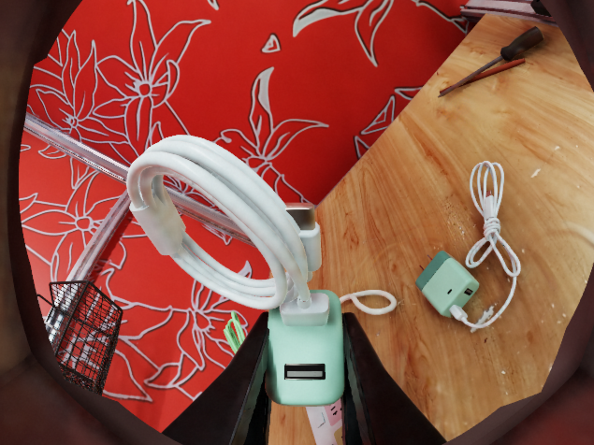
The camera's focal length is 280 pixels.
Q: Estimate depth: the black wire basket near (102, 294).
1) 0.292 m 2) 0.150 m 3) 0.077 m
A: 1)
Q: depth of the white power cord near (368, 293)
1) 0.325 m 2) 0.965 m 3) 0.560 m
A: 1)
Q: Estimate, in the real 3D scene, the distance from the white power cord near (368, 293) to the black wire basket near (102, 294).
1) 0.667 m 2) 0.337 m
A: 2)
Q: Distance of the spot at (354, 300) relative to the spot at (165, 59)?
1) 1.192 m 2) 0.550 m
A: 2)
